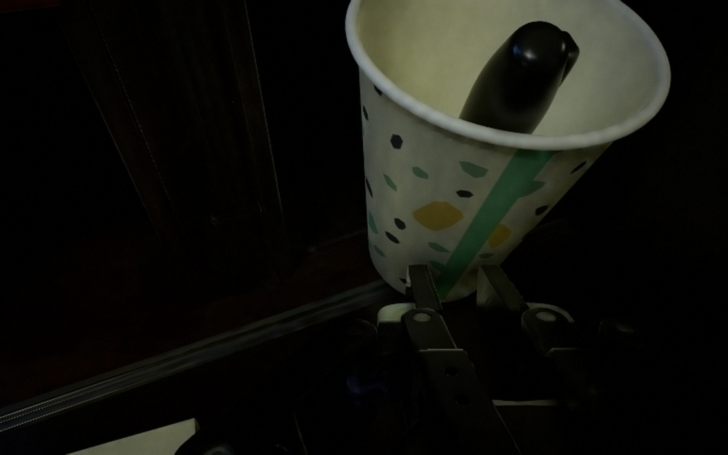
* **the spot at pixel x=578, y=104 distance from viewpoint:** 16 cm
* **the spot at pixel x=39, y=40 camera depth:** 31 cm
* **sensor-to-spot at pixel x=32, y=267 distance:** 21 cm
